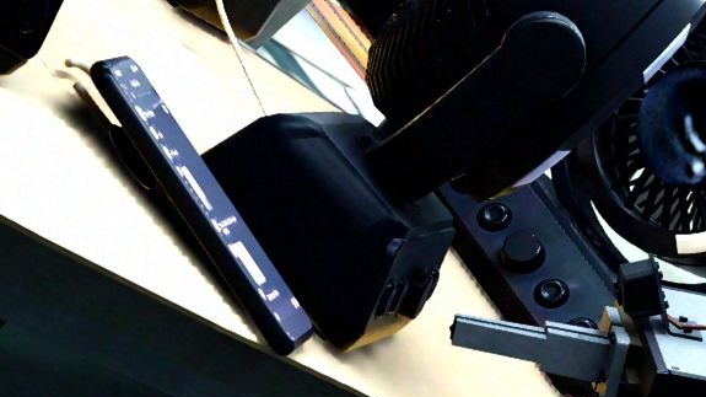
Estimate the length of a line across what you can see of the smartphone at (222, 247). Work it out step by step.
True size ~ 16.4 cm
Endpoints: (96, 61), (292, 351)
Size in pixels = sqrt((292 - 96)**2 + (351 - 61)**2) = 350 px
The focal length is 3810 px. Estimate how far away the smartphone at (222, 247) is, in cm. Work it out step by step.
Distance from the camera = focal length * true size / size in pixels = 3810 * 16.4 / 350 = 178.5 cm
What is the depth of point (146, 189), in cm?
182.6
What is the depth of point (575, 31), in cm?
186.6
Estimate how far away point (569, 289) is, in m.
2.42
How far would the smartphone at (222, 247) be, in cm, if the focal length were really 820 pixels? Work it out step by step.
Distance from the camera = focal length * true size / size in pixels = 820 * 16.4 / 350 = 38.4 cm
